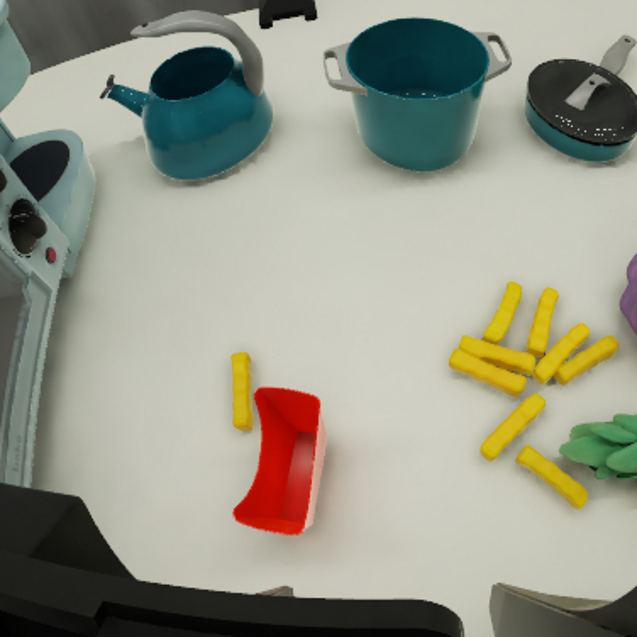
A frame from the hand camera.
In the wrist cam view, is the teal pot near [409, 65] up or down from where the gripper points, and by how much, in m? Answer in a sentence.
Offset is 0.200 m up.
Estimate the sideways and vertical offset of point [70, 217] from the gripper's line of sight. Give it in m. Tell me briefly.
Roughly 0.260 m to the left and 0.082 m up.
How far must I translate sideways so my jaws align with point [622, 390], in m? Tell me briefly.
About 0.161 m to the right, I think.
to point at point [634, 105] how must the gripper move in left right and up down
Give it in m. Answer in a sentence.
Correction is 0.224 m to the right and 0.172 m up.
The yellow fry near [492, 446], relative to the gripper: left side or right side? Tell me briefly.
Right, that's it.
